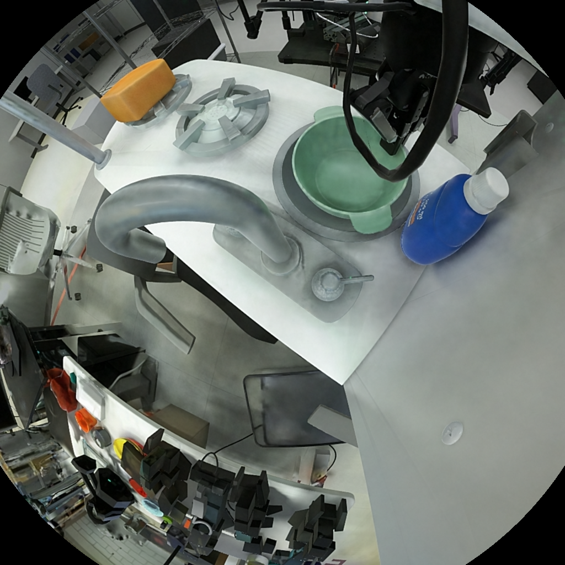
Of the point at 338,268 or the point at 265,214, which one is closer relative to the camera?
the point at 265,214

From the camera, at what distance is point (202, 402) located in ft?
3.695

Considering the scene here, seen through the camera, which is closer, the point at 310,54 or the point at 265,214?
the point at 265,214

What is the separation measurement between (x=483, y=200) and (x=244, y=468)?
65.4 cm

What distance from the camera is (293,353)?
1.077 m

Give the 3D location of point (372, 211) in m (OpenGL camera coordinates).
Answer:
(0.082, 0.065, -0.194)

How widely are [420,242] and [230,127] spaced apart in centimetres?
23.3

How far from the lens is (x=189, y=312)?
1177 millimetres

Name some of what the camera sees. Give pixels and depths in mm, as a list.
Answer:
- tap knob (327, 288): 155 mm
- orange sponge (136, 95): 212 mm
- tap spout (250, 216): 98 mm
- blue detergent bottle (432, 213): 138 mm

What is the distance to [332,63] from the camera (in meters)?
0.392

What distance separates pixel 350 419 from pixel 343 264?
14.72 inches

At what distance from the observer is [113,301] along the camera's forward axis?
1277mm

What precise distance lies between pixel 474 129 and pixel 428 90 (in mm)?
1824

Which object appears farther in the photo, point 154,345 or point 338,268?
point 154,345

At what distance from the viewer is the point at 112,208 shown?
7.3 cm

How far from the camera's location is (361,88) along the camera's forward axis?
119 millimetres

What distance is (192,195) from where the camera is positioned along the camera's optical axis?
0.077 metres

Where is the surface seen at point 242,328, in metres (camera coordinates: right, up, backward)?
(-0.120, -0.137, -0.681)
